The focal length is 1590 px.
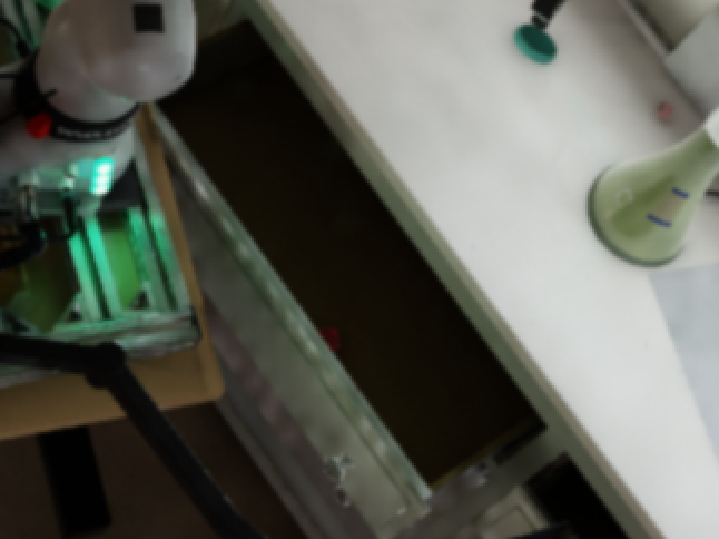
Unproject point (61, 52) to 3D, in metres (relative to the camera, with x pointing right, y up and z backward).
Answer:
(-0.283, 0.206, -1.520)

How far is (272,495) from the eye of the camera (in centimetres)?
257.7

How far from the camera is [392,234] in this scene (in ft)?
6.932

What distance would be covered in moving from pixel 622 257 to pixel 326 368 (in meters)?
0.386

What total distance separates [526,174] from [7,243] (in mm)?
618

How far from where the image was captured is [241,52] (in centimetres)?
209.4

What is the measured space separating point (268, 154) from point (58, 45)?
0.614 meters

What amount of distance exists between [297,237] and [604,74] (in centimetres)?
44.9

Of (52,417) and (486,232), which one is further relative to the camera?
(486,232)

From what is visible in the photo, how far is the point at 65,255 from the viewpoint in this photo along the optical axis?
5.746ft

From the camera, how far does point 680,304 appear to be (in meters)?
1.917

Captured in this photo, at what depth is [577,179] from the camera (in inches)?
76.70

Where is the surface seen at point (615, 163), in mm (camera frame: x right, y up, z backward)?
(321, 133, -1978)

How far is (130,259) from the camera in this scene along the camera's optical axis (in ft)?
5.872

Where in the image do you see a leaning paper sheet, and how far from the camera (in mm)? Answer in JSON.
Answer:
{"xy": [713, 52], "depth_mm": 1996}

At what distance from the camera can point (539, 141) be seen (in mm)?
1954

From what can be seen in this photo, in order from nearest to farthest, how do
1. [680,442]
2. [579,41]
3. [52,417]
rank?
[52,417], [680,442], [579,41]

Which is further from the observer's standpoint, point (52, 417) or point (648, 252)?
point (648, 252)
